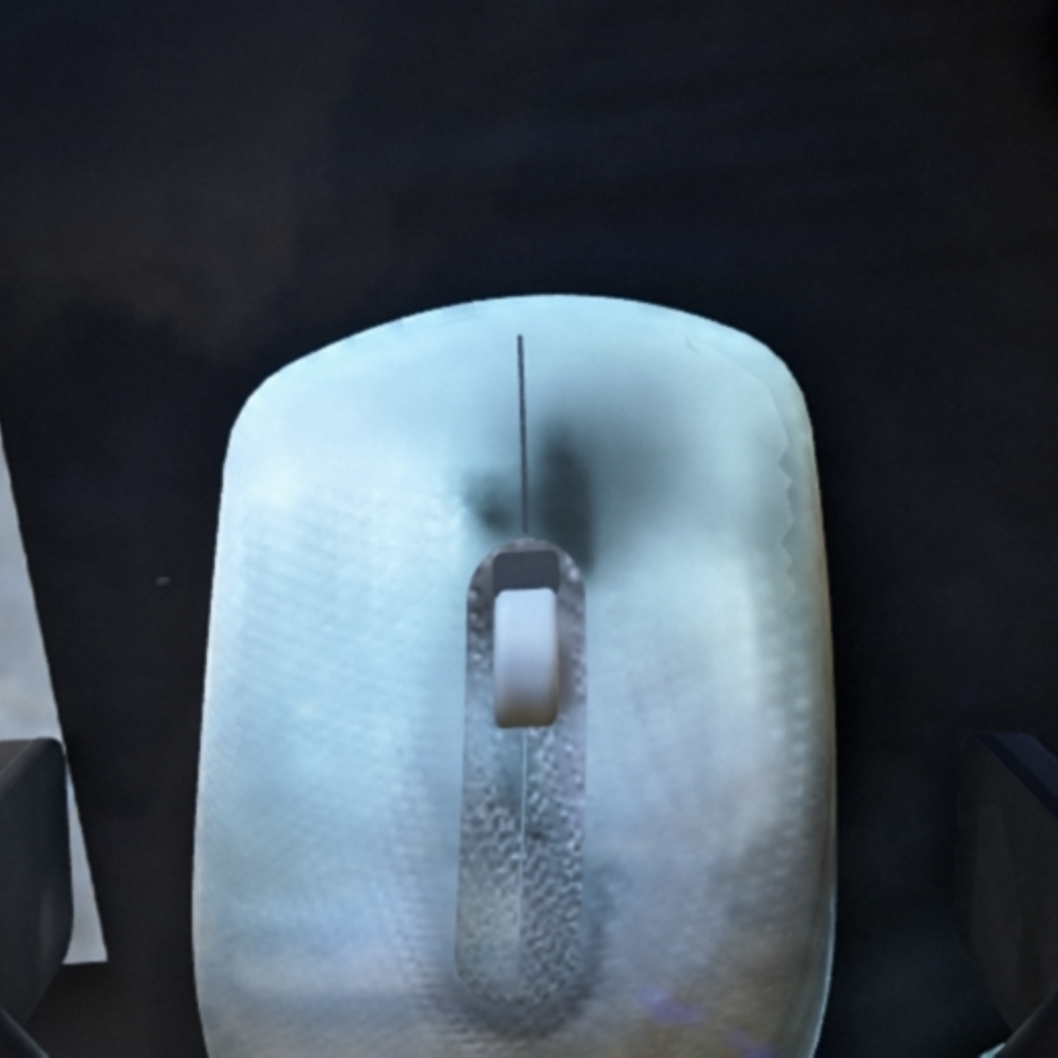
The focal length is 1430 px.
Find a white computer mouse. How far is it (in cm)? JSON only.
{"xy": [514, 500], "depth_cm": 12.6}
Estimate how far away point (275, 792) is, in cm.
12.5
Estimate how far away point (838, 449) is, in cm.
14.7
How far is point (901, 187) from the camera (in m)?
0.142
